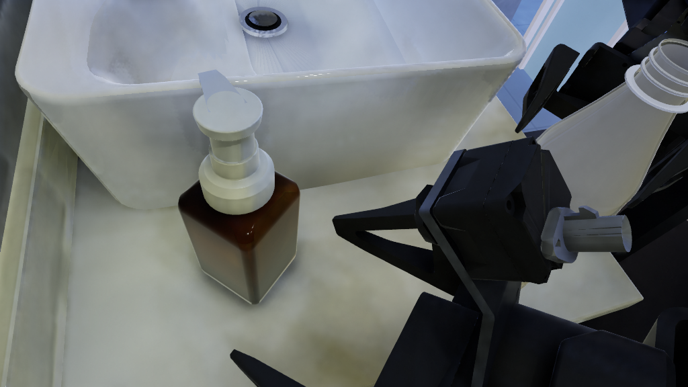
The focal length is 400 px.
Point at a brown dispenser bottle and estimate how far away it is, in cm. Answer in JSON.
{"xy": [266, 238], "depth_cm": 24.6}
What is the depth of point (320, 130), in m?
0.313
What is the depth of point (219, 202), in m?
0.224
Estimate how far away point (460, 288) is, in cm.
20.2
